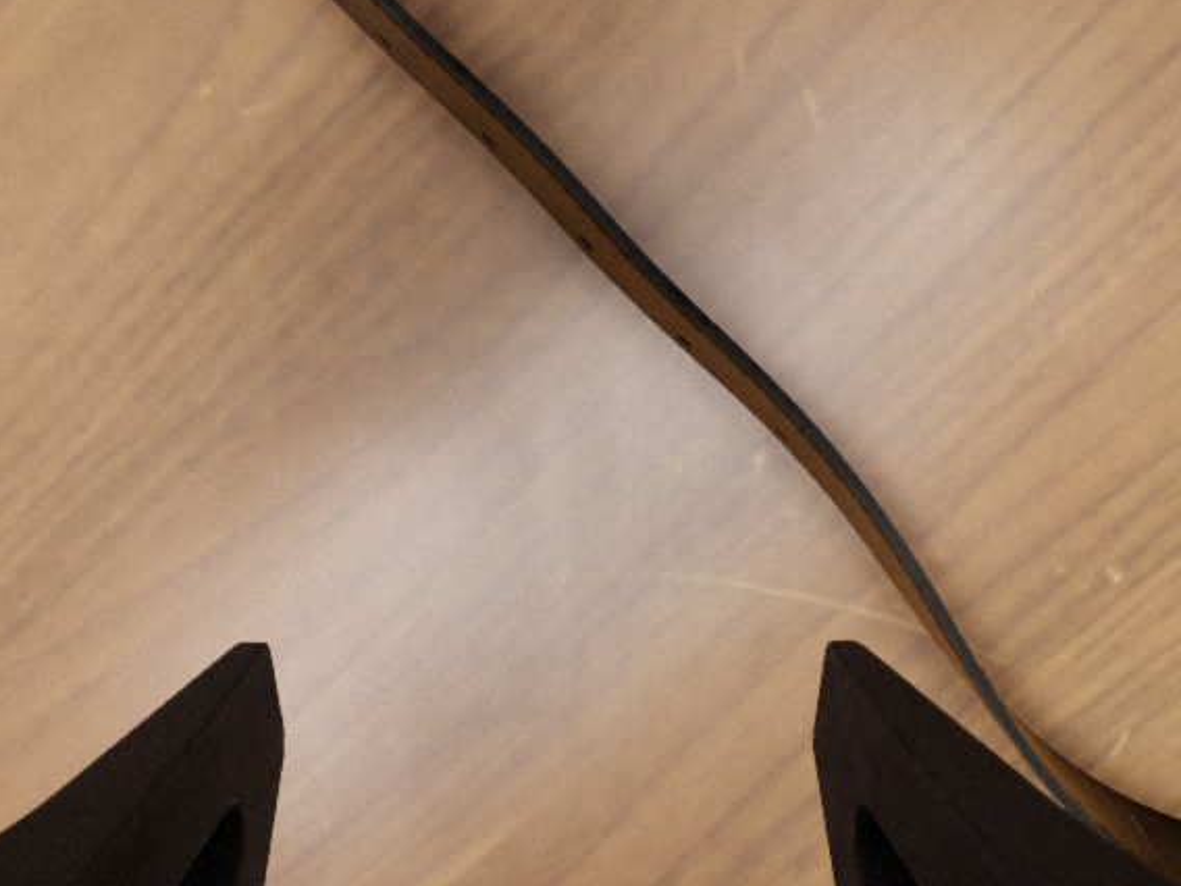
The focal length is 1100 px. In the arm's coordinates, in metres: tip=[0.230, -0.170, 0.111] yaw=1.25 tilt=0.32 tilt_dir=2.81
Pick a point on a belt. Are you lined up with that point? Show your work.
Belt: pixel (1163, 843)
Where the gripper would land: (545, 437)
Offset right in the picture ≈ 0.119 m
Offset up in the picture ≈ -0.079 m
Picture right, in the arm's axes = (cos(yaw), sin(yaw)) = (cos(1.25), sin(1.25)) = (0.315, 0.949)
Picture up, in the arm's axes = (-sin(yaw), cos(yaw)) = (-0.949, 0.315)
Move = offset right × picture right + offset up × picture up = 0.119 × (0.315, 0.949) + (-0.079) × (-0.949, 0.315) = (0.112, 0.088) m
Target = tip + move = (0.230, -0.170) + (0.112, 0.088) = (0.342, -0.082) m
Distance to move = √(0.112² + 0.088²) = 0.142 m
Lined up (within 0.02 m)? 0.142 ≥ 0.02, so no
